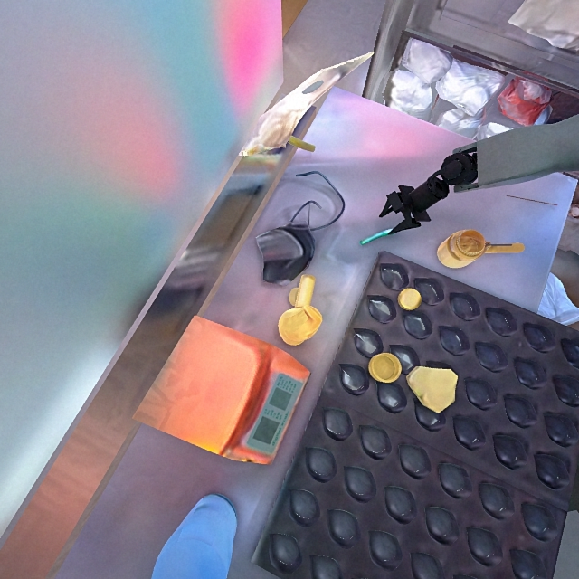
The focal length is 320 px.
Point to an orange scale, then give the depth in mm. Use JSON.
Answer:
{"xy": [199, 399], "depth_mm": 718}

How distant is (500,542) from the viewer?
713 millimetres

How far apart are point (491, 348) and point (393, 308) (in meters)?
0.269

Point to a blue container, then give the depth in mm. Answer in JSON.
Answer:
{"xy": [191, 557], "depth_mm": 556}

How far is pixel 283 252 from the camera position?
2.861ft

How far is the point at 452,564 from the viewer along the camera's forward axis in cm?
70.4

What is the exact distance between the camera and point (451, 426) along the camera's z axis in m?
0.772

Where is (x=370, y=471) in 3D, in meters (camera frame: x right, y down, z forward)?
(0.188, 0.422, 0.751)

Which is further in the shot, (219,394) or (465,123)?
(465,123)

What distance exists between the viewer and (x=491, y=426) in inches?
30.39

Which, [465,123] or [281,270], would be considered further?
[465,123]

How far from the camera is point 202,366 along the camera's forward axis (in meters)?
0.736

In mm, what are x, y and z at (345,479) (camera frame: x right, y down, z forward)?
(130, 442, 755)

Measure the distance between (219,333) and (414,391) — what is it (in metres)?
0.488

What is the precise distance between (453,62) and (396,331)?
1387 mm

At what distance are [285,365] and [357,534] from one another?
0.405 metres

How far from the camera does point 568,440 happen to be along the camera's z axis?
2.547ft

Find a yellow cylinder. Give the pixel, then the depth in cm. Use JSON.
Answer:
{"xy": [299, 301], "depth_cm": 82.9}

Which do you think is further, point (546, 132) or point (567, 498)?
point (567, 498)

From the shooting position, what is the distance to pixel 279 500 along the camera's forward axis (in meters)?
0.737

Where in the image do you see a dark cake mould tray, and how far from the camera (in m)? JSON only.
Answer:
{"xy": [503, 441], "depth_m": 0.781}
